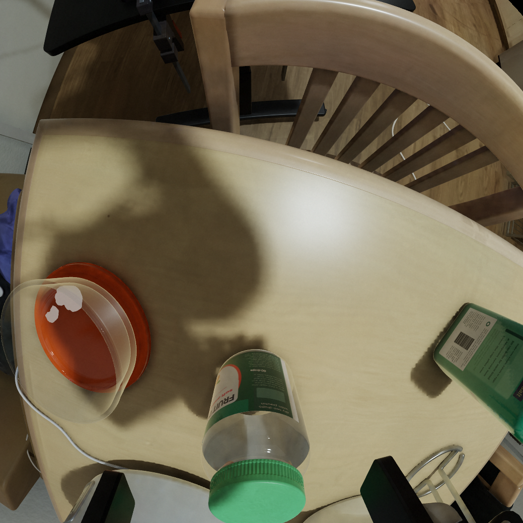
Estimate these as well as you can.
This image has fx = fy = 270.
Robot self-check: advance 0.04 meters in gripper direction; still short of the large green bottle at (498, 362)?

yes

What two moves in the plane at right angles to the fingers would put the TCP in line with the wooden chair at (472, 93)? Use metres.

0.217 meters to the right / 0.224 meters up

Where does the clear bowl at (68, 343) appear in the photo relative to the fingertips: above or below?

above

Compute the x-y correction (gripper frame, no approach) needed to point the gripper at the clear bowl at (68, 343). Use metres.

0.189 meters to the left / 0.042 meters down

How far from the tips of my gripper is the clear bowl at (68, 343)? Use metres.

0.267 meters

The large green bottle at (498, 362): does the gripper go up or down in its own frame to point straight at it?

down

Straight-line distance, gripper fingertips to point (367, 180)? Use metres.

0.255 meters

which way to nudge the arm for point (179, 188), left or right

left

